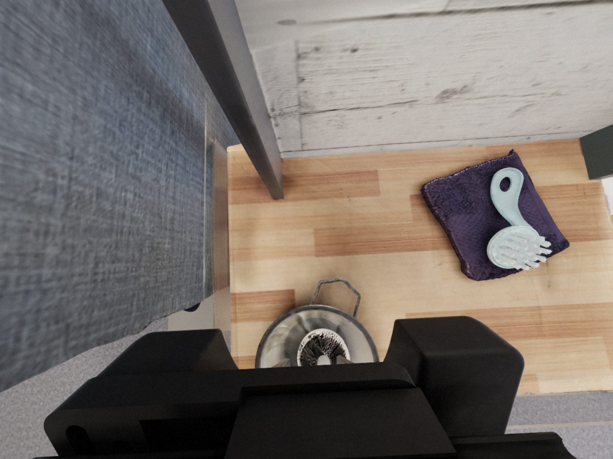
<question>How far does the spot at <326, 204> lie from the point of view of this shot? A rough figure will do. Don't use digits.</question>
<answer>Twenty centimetres</answer>
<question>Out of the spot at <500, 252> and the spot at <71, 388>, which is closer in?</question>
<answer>The spot at <500, 252></answer>
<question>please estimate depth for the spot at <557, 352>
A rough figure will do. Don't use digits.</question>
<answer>Eighteen centimetres</answer>
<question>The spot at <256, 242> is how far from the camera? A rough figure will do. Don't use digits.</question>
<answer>Nineteen centimetres</answer>
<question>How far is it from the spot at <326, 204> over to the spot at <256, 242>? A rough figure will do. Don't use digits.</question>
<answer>Eight centimetres</answer>
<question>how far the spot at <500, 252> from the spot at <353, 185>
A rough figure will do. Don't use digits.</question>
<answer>Fifteen centimetres</answer>
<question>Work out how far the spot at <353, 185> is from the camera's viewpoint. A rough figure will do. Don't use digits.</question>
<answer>Twenty centimetres</answer>
